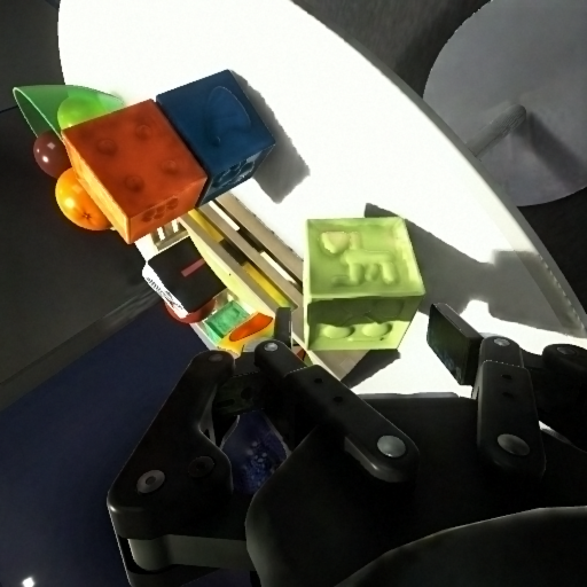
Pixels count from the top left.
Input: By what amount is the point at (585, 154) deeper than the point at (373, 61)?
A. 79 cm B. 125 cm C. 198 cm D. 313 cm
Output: A. 79 cm
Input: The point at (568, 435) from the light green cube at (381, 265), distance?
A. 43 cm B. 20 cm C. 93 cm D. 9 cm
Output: D. 9 cm
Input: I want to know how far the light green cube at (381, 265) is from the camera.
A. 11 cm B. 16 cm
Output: B. 16 cm
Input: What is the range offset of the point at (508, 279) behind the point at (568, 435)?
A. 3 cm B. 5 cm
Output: B. 5 cm
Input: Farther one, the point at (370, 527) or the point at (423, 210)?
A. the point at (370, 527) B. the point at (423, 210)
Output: B. the point at (423, 210)
